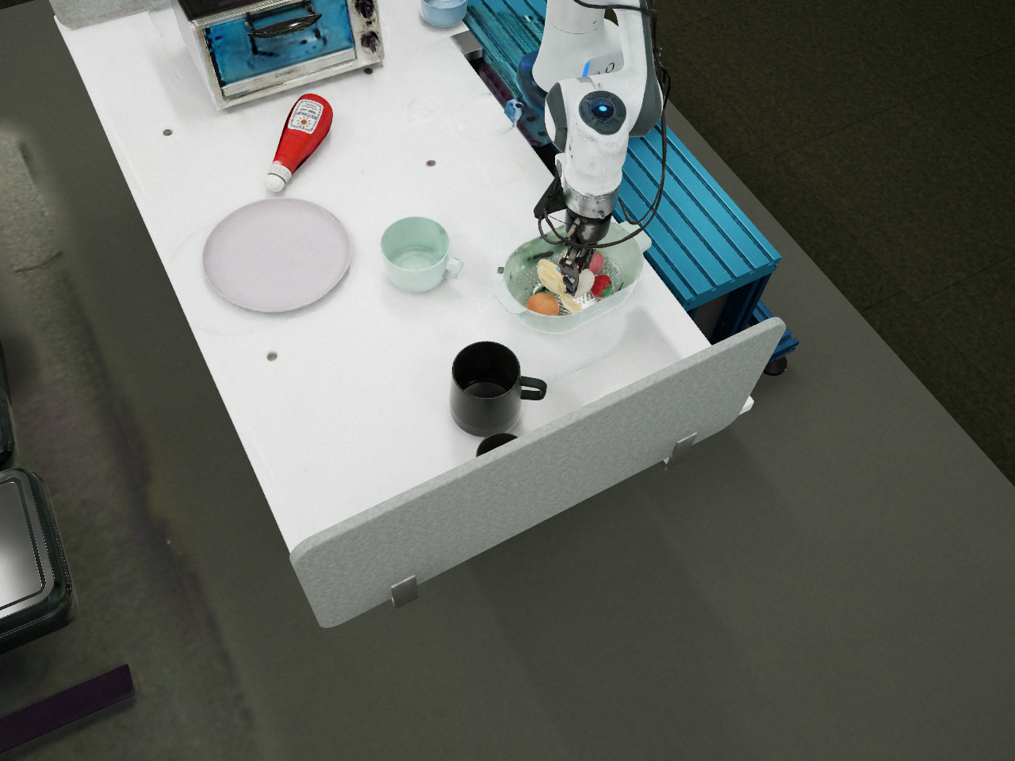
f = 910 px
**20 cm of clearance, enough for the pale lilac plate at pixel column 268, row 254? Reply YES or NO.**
NO

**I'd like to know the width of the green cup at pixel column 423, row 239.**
13 cm

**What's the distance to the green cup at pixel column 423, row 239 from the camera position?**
171 cm

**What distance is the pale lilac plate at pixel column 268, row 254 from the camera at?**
170 cm

